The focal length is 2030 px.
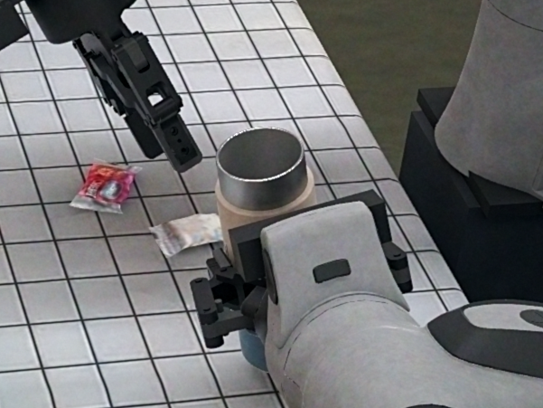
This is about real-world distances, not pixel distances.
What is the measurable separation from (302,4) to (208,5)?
150.9 centimetres

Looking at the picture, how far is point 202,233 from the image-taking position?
1521 millimetres

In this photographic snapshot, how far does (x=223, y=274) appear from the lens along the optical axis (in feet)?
4.27

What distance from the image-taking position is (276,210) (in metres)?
1.29

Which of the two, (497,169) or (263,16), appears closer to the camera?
(497,169)

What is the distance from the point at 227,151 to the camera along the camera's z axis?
131.0 cm

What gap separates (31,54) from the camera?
1.71m

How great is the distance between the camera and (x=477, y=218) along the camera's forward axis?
162.1cm

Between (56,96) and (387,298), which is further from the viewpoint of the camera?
(56,96)

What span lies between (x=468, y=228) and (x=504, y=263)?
55 millimetres

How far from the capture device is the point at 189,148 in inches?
56.00

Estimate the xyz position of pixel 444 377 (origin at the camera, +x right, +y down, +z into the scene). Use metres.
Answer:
(0.090, 0.090, 1.060)

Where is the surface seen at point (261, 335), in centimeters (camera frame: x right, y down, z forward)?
(-0.6, 7.9, 123.1)

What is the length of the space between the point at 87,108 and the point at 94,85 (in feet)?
0.12

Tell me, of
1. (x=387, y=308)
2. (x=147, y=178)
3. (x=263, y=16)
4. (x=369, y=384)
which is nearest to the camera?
(x=369, y=384)

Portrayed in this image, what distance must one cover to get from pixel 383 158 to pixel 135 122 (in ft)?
0.80

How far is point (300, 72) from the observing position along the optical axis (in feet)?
5.72
